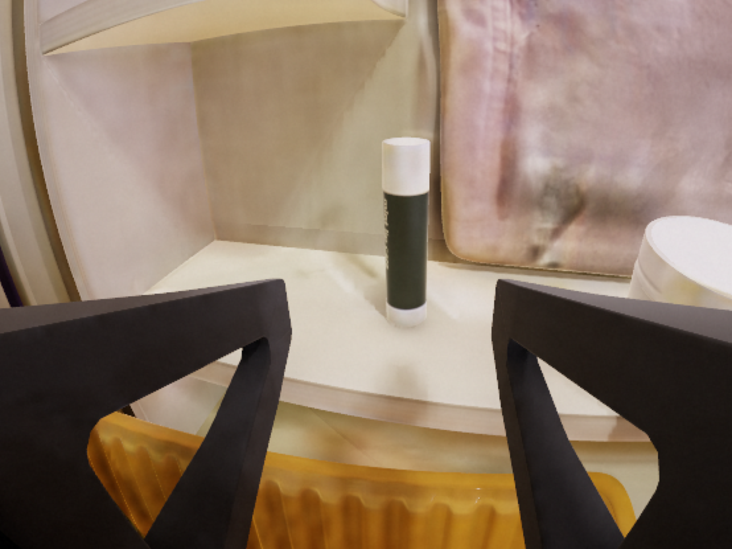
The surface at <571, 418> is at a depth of 4.4 inches.
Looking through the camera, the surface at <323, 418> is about 9.6 inches away.
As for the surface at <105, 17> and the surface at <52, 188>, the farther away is the surface at <52, 188>.
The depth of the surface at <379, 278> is 7.6 inches.
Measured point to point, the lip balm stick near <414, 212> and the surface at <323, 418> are 6.2 inches apart.
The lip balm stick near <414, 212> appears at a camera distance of 5.3 inches.
